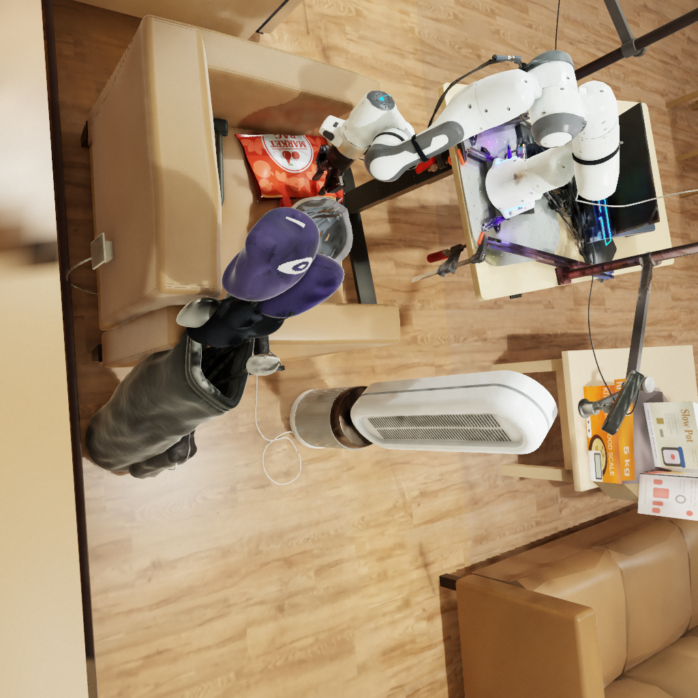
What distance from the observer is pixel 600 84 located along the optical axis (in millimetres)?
1450

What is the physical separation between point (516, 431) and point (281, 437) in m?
0.97

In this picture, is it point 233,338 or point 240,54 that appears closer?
point 233,338

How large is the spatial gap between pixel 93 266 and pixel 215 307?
20.78 inches

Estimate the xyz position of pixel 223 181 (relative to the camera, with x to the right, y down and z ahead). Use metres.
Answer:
(-0.345, -0.462, 1.766)

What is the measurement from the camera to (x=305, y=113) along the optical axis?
5.895 ft

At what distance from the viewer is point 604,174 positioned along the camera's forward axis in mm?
1647

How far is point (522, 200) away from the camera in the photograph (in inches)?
75.38

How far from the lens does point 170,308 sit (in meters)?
1.41

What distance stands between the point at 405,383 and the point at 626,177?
988 mm

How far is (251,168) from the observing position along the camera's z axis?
1.81 m

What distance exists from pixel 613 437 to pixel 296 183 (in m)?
1.64

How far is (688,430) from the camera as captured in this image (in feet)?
8.39

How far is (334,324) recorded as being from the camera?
1663mm

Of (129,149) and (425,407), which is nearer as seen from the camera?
(129,149)

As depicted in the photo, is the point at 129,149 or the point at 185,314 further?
the point at 129,149

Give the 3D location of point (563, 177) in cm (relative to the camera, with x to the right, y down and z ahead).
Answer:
(60.0, -48.0, 179.2)
